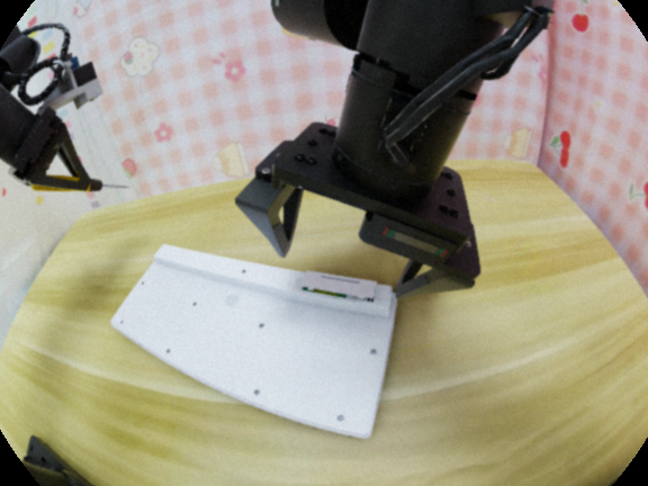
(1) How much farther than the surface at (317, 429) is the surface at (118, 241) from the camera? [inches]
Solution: ~7.5 in
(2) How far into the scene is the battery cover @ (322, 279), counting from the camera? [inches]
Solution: ~8.5 in
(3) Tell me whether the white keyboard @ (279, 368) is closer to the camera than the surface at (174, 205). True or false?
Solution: True
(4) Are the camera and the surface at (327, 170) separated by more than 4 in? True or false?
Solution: True
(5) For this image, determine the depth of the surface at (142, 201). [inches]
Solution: ~16.8 in
